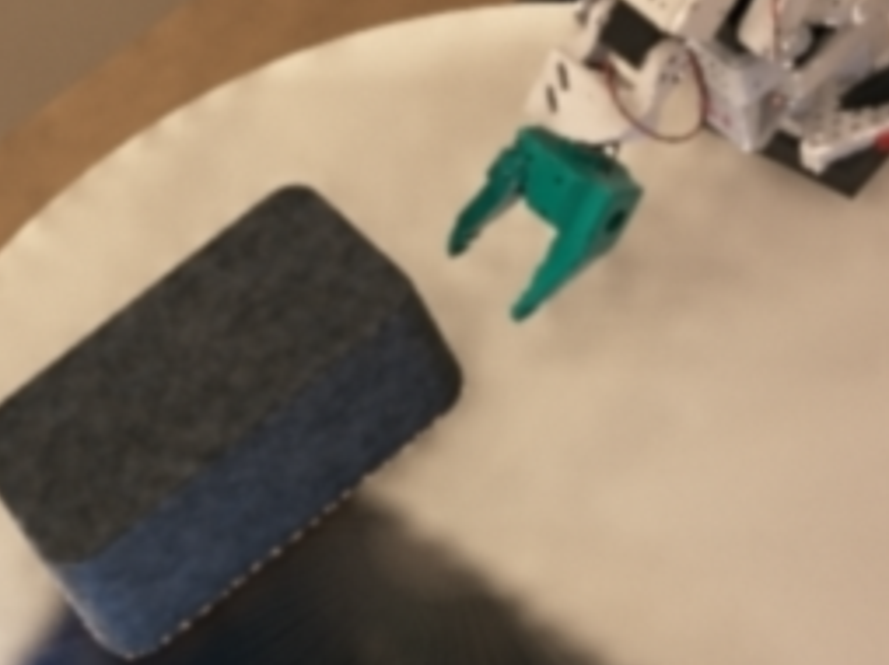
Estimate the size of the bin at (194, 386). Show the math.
Actual span: about 23.5 cm
Opposite edges: (38, 556), (402, 273)
Apparent span = sqrt((402 - 38)^2 + (556 - 273)^2) = 461 px
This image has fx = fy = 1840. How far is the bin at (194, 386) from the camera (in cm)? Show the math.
Distance from the camera = focal length * actual span / apparent span = 1840 * 23.5 / 461 = 93.8 cm
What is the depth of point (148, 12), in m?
2.314
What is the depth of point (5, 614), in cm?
102.4
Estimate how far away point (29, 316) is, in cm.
114.2
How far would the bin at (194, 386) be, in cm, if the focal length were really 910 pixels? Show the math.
Distance from the camera = focal length * actual span / apparent span = 910 * 23.5 / 461 = 46.4 cm
